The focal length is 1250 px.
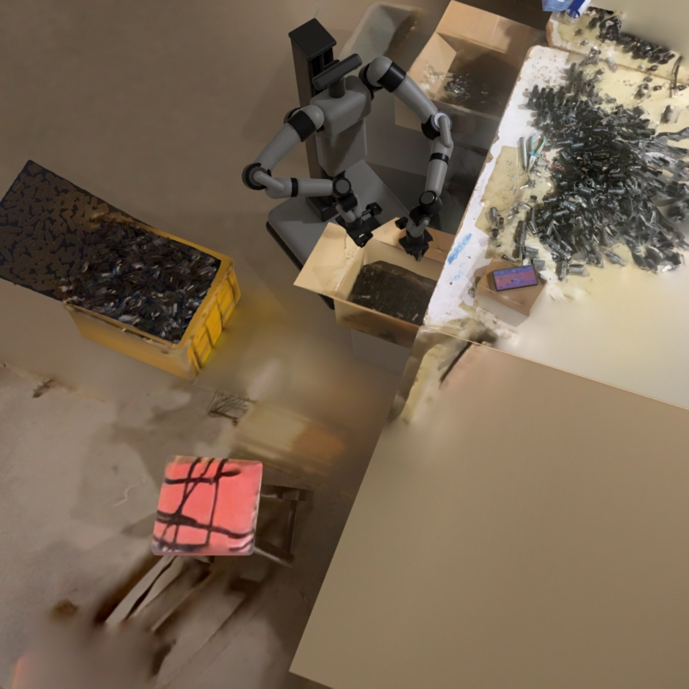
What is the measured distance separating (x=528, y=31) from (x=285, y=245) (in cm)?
126.6

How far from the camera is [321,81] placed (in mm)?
4052

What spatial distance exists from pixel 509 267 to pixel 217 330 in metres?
1.362

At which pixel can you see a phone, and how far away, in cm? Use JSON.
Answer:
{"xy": [500, 276], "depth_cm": 410.0}

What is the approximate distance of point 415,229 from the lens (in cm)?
415.6

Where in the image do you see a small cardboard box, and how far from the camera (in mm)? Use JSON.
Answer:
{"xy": [530, 295], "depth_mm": 4079}

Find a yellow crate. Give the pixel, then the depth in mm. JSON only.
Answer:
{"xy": [136, 344], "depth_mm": 4832}

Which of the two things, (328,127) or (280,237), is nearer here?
(328,127)

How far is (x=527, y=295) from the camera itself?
4.080 m

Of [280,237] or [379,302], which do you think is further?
[280,237]

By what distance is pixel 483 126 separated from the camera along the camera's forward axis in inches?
188.29

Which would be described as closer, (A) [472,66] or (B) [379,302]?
(B) [379,302]

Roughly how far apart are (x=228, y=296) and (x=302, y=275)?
1.766ft

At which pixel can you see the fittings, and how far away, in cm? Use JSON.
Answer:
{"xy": [456, 91], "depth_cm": 500.7}

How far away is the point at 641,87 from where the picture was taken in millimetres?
4439

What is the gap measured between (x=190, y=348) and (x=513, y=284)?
1339 millimetres

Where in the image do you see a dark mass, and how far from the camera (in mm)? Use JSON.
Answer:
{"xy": [414, 285], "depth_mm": 4650}

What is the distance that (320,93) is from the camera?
4.200 m

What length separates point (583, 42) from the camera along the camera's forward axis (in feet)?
14.929

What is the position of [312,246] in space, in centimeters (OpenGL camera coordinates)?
(-12.6, 38.7, -494.6)

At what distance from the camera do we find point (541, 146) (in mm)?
4371

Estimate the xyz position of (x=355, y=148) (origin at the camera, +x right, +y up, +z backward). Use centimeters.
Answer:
(4.0, 70.0, -446.2)
